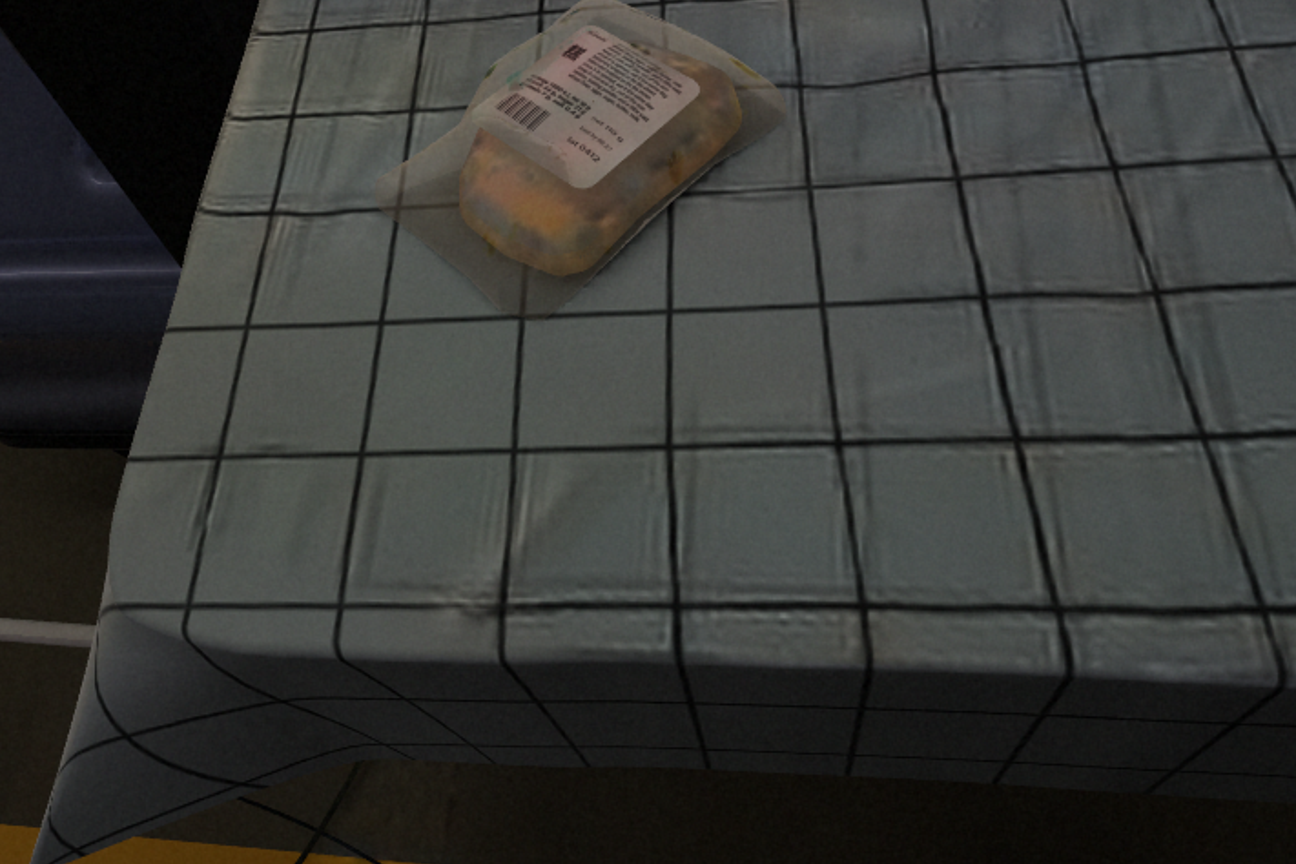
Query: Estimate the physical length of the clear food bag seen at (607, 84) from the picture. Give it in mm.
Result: 137 mm.
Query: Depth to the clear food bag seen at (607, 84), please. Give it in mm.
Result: 384 mm.
